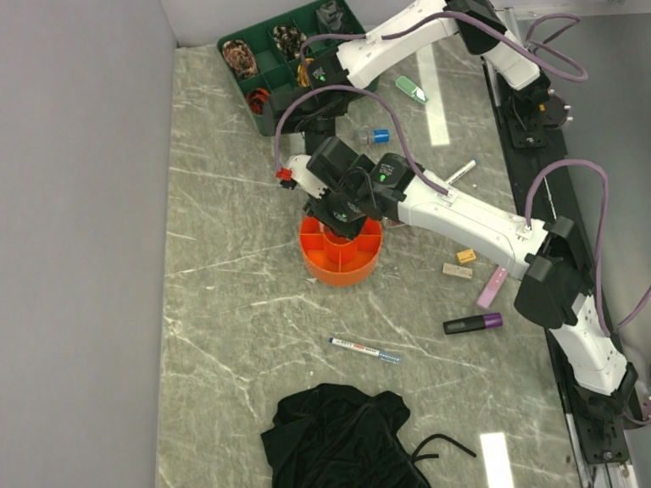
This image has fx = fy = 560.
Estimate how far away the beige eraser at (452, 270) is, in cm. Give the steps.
Physical size ≈ 5.6 cm
Endpoints: (442, 268), (471, 274)
Size in the image = √((471 - 442)² + (274 - 268)²) = 30 px
Depth = focal length · physical size / size in the image = 560 · 5.6 / 30 = 104.5 cm
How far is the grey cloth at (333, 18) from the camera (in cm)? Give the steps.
Physical size ≈ 6.4 cm
Endpoints: (318, 22), (346, 16)
Size in the image = √((346 - 318)² + (22 - 16)²) = 29 px
Depth = focal length · physical size / size in the image = 560 · 6.4 / 29 = 123.6 cm
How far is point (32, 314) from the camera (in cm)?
62.4
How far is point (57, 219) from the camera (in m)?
0.693
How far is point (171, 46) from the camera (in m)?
1.288
